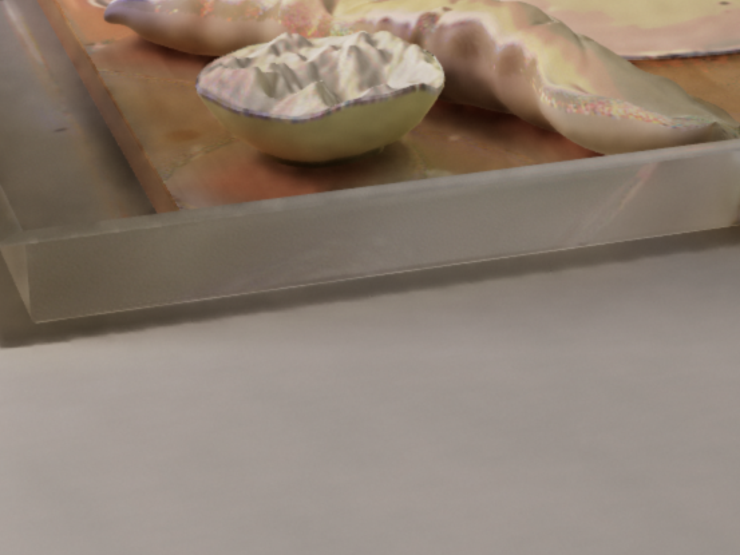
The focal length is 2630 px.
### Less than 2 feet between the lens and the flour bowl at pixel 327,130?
no

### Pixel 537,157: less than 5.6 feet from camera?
yes

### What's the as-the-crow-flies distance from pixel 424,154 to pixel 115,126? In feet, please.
0.6 feet

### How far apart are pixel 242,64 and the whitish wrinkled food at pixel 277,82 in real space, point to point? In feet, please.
0.1 feet

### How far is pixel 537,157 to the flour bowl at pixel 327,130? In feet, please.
0.3 feet

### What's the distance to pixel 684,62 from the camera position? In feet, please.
4.4 feet

